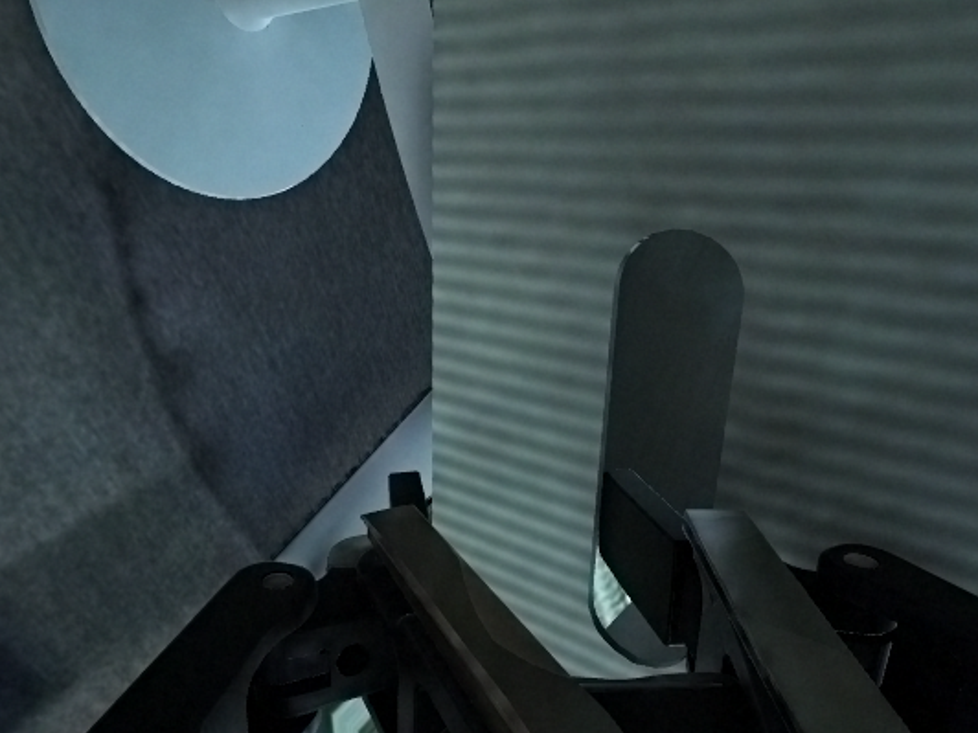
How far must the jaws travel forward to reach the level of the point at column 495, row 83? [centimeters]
around 0.8 cm

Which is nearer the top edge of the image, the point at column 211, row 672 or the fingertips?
the fingertips

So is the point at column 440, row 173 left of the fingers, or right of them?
left

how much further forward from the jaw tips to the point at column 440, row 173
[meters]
around 0.019 m

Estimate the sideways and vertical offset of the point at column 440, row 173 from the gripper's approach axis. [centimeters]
left 1.5 cm, up 7.6 cm

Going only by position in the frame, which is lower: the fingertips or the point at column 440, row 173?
the fingertips

